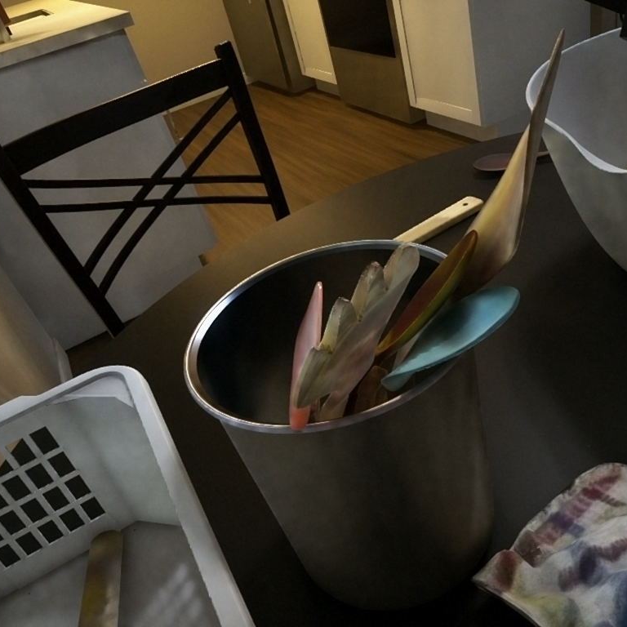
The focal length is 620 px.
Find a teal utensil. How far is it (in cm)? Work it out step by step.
Location: (438, 335)
Edges: (381, 380), (516, 289)
Apparent size = sqrt((516 - 381)^2 + (380 - 289)^2) = 163 px
Real size ≈ 6.6 cm
Distance = focal length * real size / apparent size = 620 * 6.6 / 163 = 25.1 cm
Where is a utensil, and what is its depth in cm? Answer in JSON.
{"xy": [356, 321], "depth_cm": 15.1}
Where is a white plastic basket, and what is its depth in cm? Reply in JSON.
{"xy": [101, 451], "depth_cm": 39.5}
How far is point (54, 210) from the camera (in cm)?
100.7
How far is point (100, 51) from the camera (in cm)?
177.3
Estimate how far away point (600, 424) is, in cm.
40.7
